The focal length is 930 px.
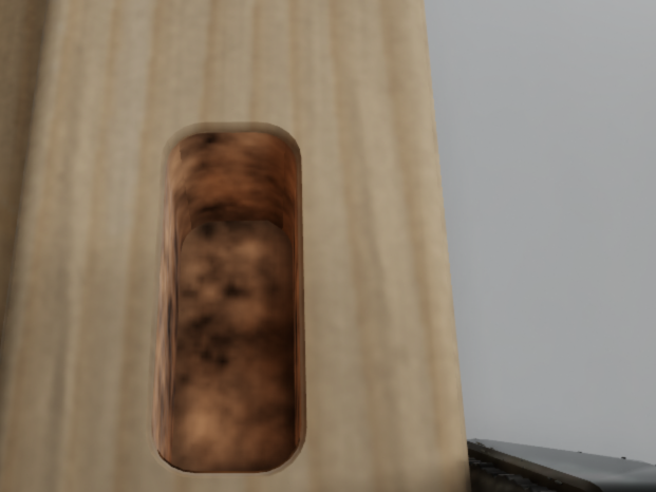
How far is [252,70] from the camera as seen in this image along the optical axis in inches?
3.17

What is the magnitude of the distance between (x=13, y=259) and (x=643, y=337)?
8.8cm

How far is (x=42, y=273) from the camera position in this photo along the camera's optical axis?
2.77 inches

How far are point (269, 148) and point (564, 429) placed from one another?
6.2 centimetres

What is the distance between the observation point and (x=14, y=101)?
114 millimetres

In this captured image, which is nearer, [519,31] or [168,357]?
[168,357]

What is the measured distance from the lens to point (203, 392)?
0.272 ft

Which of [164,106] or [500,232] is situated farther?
[500,232]

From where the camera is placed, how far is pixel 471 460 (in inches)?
2.72

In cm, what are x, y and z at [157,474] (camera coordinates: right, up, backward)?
(-1.2, -1.6, -6.4)

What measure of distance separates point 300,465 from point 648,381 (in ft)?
0.243

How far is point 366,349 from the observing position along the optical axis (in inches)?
2.72

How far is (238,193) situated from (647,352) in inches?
2.64

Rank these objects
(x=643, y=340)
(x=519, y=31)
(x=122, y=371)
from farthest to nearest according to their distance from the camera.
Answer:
(x=519, y=31)
(x=643, y=340)
(x=122, y=371)

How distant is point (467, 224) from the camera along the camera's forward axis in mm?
134

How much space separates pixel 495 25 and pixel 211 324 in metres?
0.087

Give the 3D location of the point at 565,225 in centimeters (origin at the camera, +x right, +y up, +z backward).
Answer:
(3.4, 0.3, -13.5)

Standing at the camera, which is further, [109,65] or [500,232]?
[500,232]

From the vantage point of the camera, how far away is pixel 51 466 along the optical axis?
63 millimetres

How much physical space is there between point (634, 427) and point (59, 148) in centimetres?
8.2

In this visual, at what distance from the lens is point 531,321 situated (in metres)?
0.128

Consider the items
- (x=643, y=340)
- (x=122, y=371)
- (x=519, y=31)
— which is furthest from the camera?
(x=519, y=31)

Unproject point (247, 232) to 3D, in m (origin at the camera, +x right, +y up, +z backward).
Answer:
(-0.008, 0.001, -0.091)
